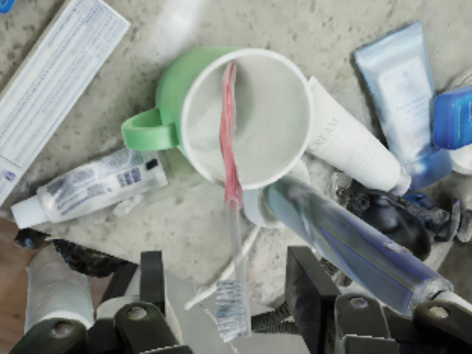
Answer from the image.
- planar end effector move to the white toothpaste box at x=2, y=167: left by 11 centimetres and up by 0 centimetres
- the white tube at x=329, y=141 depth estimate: 36 centimetres
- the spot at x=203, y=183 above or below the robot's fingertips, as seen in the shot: above
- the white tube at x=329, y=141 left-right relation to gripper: right
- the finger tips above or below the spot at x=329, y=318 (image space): above
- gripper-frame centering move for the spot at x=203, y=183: right by 1 centimetre and down by 3 centimetres
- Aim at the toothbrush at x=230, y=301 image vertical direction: down
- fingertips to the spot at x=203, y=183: 19 centimetres
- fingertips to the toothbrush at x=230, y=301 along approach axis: 3 centimetres
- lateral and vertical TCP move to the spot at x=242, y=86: right by 4 centimetres and up by 4 centimetres
